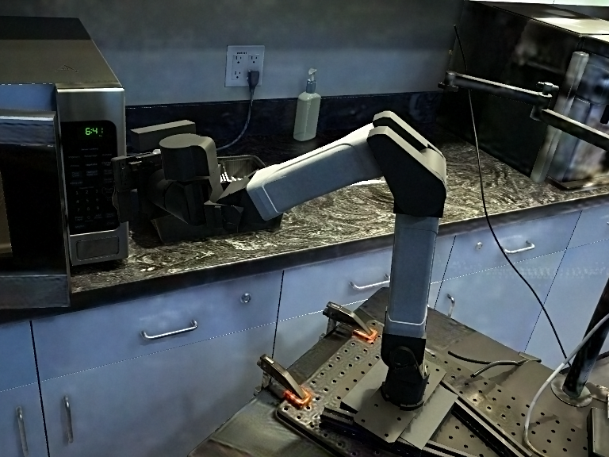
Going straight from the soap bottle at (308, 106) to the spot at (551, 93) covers 0.7 m.
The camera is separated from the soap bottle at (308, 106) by 1.7 m.
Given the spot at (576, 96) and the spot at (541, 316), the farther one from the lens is the spot at (541, 316).
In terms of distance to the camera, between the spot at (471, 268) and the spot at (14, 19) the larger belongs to the spot at (471, 268).
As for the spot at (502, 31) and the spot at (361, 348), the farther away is the spot at (502, 31).
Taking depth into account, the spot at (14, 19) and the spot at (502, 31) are 1.3 m apart.
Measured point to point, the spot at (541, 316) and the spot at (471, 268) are 0.5 m apart.
